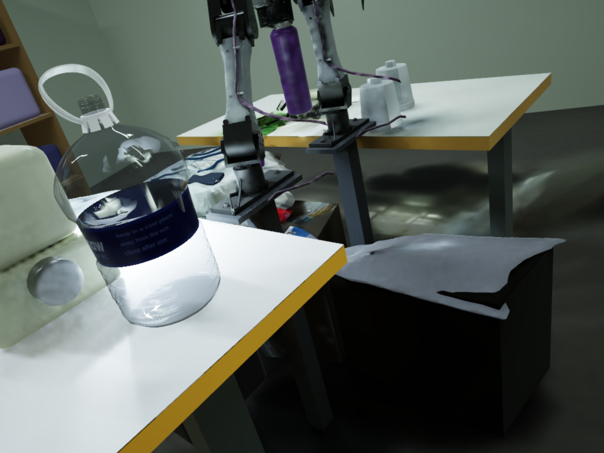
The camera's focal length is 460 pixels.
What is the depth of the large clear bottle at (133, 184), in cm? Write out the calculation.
Real size ≈ 17.5 cm
Opposite edges: (71, 221), (186, 154)
Size in the image = √((186 - 71)² + (221 - 154)²) = 133 px
Depth = focal length · real size / size in the image = 460 · 17.5 / 133 = 60.5 cm
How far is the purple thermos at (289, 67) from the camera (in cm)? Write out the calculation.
Real size ≈ 8.7 cm
Opposite edges: (278, 70), (304, 65)
Size in the image = √((304 - 278)² + (70 - 65)²) = 26 px
Depth = focal length · real size / size in the image = 460 · 8.7 / 26 = 153.9 cm
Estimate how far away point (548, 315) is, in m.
1.244
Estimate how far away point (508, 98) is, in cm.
138.1
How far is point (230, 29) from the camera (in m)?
0.998
